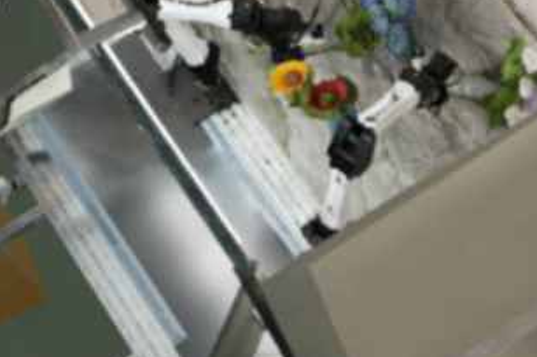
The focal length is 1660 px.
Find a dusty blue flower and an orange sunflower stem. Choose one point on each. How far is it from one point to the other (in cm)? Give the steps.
Dusty blue flower: pixel (378, 34), depth ≈ 418.1 cm
Orange sunflower stem: pixel (291, 83), depth ≈ 393.1 cm
Difference across the image ≈ 24.6 cm
Depth difference = 418.1 − 393.1 = 25.0 cm
Total distance = √(difference across the image² + depth difference²) = √(24.6² + 25.0²) = 35.1 cm
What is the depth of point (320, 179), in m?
4.28
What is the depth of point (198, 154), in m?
4.35
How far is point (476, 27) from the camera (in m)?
4.41
